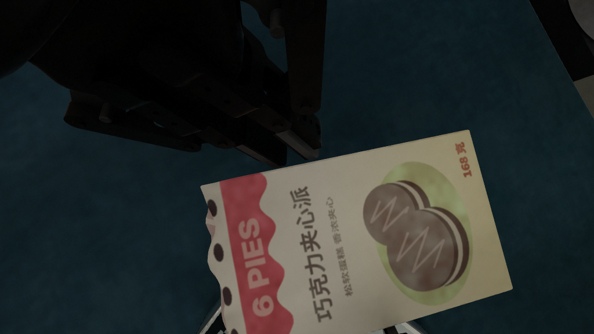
Could you estimate how far the point at (89, 289) is from the camera? Measure in m. Just the number.

0.298

Could you estimate how far the point at (13, 256) is from the camera? Measure in m. Just the number.

0.295

Could you estimate how far the point at (40, 33) is from the camera? Measure in m. Just the number.

0.064

Could you estimate how far the point at (448, 4) is from the camera? Measure in m. Just the number.

0.342

Could you estimate how far the point at (542, 83) is from the camera? Measure in m. Just the number.

0.344

Could you estimate how far the point at (189, 21) is from the camera? Measure in m. Just the number.

0.087

the depth at the point at (4, 155)? Measure in m. Just the number.

0.300

